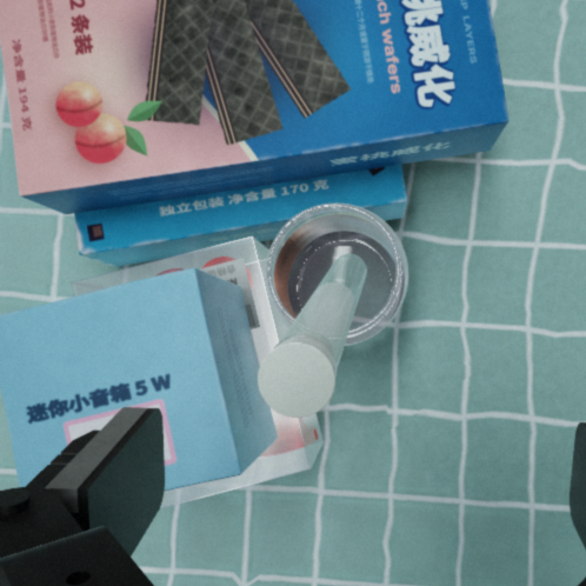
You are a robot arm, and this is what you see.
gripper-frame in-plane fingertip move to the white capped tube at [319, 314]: 17 millimeters left, 10 millimeters up
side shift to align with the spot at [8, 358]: 118 millimeters left
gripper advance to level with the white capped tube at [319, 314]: 77 millimeters
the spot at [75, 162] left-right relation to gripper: Left
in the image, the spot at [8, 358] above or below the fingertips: Above
